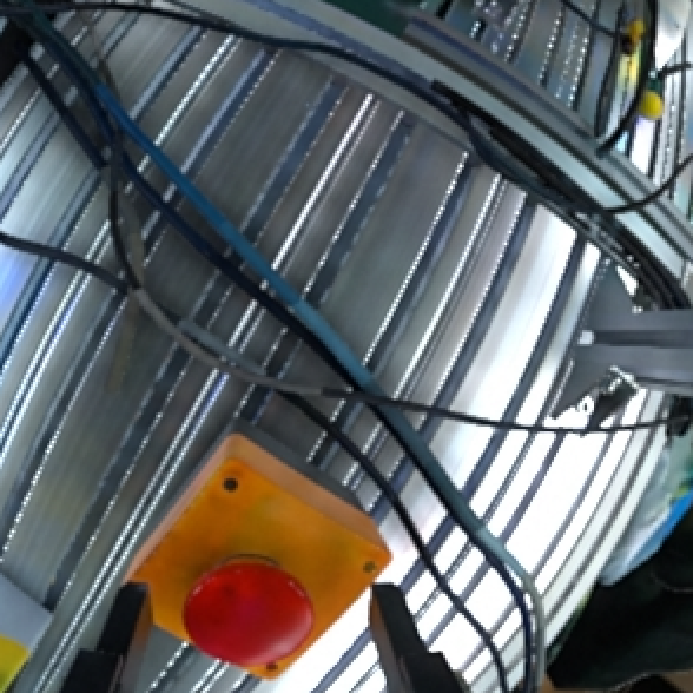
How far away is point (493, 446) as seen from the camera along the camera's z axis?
237 mm

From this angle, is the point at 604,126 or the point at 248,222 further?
the point at 604,126

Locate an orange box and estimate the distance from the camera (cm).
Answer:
(260, 555), 13.8 cm

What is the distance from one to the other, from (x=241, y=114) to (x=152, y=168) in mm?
51

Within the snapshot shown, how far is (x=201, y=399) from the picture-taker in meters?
0.197

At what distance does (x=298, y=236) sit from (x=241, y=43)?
0.107 meters

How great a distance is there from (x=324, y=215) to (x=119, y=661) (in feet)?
0.617

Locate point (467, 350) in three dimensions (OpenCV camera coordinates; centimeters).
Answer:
(6.3, 0.3, 23.2)

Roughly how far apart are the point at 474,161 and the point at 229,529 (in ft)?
0.708

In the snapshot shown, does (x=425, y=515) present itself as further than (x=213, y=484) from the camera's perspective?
Yes

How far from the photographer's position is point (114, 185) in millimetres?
159

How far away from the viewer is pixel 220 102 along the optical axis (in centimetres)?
19.0

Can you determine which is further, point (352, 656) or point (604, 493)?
point (604, 493)

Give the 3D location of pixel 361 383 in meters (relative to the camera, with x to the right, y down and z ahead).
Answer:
(0.007, 0.016, 0.197)

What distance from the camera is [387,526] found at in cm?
21.8

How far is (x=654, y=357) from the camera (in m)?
0.177

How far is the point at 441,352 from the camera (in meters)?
0.218

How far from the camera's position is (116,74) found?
6.98 inches
